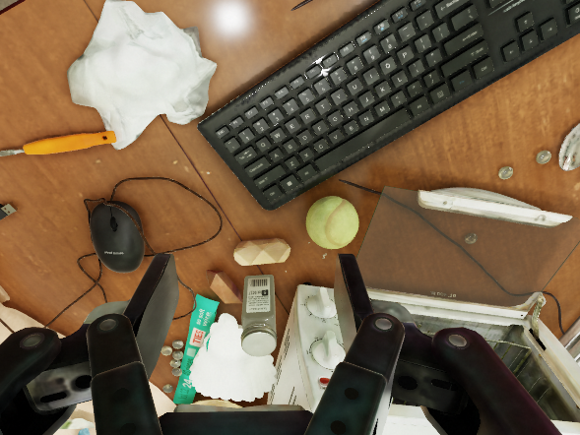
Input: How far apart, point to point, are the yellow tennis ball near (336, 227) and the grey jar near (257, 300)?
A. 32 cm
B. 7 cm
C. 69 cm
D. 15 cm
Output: D
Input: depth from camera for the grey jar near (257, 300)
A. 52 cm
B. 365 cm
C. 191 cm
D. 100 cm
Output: A
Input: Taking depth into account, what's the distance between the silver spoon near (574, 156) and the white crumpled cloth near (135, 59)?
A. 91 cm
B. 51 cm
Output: B
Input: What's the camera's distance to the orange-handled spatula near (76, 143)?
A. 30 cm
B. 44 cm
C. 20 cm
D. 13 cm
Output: B
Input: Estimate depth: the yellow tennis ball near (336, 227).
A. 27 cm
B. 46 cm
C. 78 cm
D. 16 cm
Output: B
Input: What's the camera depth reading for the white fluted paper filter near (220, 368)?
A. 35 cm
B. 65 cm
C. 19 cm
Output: B
